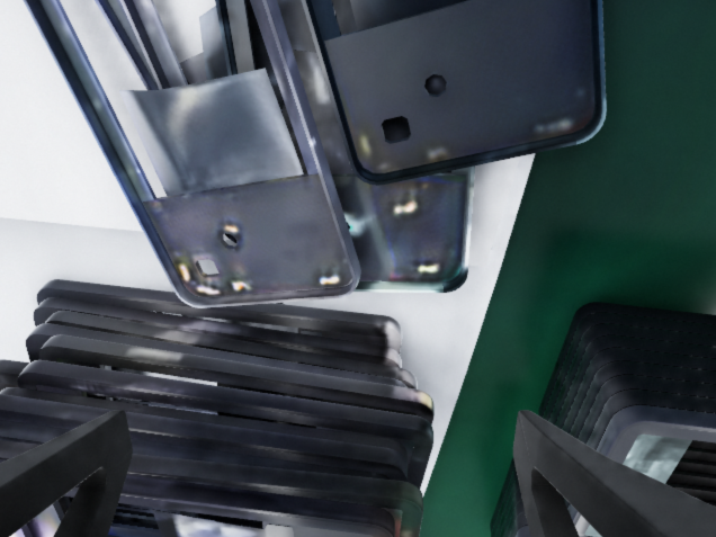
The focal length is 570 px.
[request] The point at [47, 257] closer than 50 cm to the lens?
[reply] yes
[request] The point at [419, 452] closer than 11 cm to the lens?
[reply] no
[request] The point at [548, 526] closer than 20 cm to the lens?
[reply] yes
